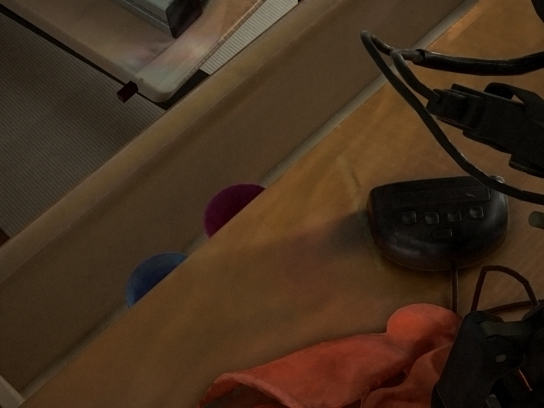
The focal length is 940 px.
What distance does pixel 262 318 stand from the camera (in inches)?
26.63

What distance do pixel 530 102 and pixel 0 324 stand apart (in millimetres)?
538

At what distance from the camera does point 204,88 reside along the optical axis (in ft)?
2.807

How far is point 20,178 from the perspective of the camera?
172.3cm

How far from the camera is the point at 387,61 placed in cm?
105.5

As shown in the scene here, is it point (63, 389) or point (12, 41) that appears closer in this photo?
point (63, 389)

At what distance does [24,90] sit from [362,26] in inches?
40.96

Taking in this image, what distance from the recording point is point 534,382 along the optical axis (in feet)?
1.544

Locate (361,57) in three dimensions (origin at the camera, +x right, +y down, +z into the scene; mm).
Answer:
(96, -157, 1006)

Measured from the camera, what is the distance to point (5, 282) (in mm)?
793

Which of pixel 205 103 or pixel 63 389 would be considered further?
pixel 205 103

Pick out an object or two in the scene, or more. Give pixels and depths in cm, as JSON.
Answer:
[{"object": "dark cable", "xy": [503, 307], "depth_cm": 65.4}]

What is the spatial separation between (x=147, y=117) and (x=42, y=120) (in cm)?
20.5

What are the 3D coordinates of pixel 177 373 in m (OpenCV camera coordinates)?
(-0.066, 0.120, 0.662)

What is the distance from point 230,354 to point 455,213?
7.37 inches

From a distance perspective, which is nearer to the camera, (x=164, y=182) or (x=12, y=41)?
(x=164, y=182)

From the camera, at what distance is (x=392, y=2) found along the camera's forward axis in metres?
0.983

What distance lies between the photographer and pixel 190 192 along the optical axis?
3.015 feet
